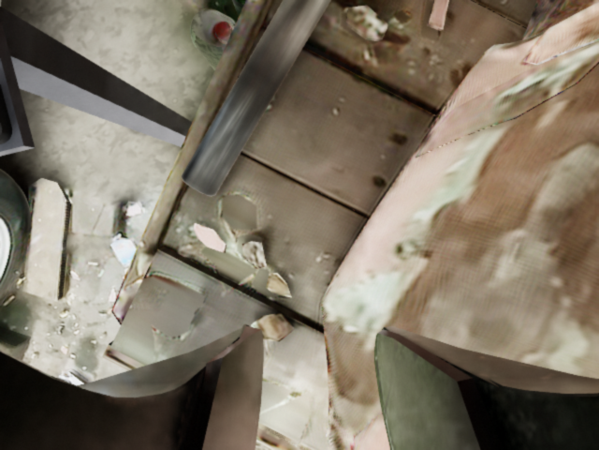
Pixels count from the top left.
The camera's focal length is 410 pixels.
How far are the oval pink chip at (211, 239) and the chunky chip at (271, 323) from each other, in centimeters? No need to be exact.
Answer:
8
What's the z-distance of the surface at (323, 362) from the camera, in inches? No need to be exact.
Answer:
13
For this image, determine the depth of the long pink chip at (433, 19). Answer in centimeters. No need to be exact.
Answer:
30
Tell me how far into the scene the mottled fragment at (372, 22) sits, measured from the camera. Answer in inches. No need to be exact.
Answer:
12
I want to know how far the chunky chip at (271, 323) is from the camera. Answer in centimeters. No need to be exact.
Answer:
31
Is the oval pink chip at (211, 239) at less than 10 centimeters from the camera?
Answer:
No
